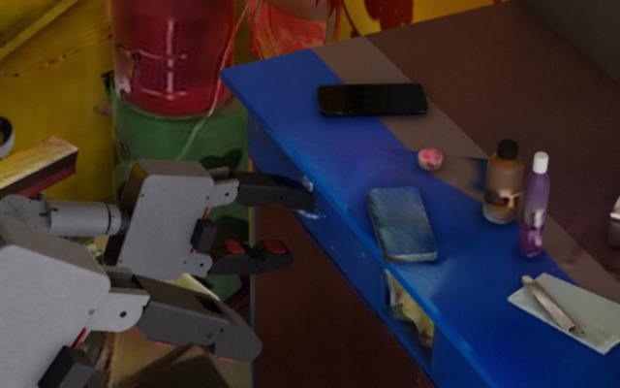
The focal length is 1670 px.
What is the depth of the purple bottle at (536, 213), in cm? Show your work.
True size ≈ 3.1 cm
Opposite edges: (522, 212), (545, 215)
Size in the image = √((545 − 522)² + (215 − 212)²) = 23 px
Depth = focal length × true size ÷ size in the image = 1670 × 3.1 ÷ 23 = 225.1 cm
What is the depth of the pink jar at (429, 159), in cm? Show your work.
True size ≈ 3.5 cm
Opposite edges: (418, 159), (442, 159)
Size in the image = 442 − 418 = 24 px
Depth = focal length × true size ÷ size in the image = 1670 × 3.5 ÷ 24 = 243.5 cm
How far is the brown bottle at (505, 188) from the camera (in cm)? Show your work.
True size ≈ 4.9 cm
Opposite edges: (485, 186), (521, 191)
Size in the image = √((521 − 485)² + (191 − 186)²) = 36 px
Depth = focal length × true size ÷ size in the image = 1670 × 4.9 ÷ 36 = 227.3 cm
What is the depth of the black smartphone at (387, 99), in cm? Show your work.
True size ≈ 16.7 cm
Opposite edges: (317, 101), (426, 98)
Size in the image = √((426 − 317)² + (101 − 98)²) = 109 px
Depth = focal length × true size ÷ size in the image = 1670 × 16.7 ÷ 109 = 255.9 cm
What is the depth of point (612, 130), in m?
2.533
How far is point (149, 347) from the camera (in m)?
3.030
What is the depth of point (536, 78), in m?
2.649
